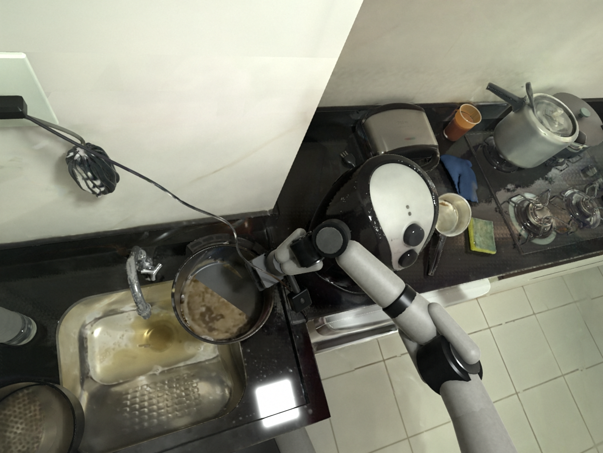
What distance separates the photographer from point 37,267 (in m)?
0.840

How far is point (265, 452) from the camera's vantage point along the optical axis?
146.2 centimetres

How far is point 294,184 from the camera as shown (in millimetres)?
1079

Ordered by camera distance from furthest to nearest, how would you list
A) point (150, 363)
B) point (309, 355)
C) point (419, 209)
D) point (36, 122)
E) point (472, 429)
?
point (150, 363), point (309, 355), point (419, 209), point (472, 429), point (36, 122)

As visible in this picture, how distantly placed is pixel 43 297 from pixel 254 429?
1.782 ft

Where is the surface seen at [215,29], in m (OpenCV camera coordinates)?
(-0.099, -0.224, 0.425)

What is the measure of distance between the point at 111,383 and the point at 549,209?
146.6 cm

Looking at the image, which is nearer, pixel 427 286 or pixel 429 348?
pixel 429 348

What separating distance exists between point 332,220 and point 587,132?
1.146 m

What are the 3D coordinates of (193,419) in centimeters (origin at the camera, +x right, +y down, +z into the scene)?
(-25.0, 44.7, 86.4)

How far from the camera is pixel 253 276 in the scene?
77.9cm

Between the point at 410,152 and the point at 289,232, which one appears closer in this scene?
the point at 289,232

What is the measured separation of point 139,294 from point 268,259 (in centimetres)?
25.0

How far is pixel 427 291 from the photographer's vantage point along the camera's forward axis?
1.055 meters

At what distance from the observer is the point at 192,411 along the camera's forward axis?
2.903ft

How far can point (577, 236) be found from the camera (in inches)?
50.58

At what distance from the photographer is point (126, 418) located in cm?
86.6
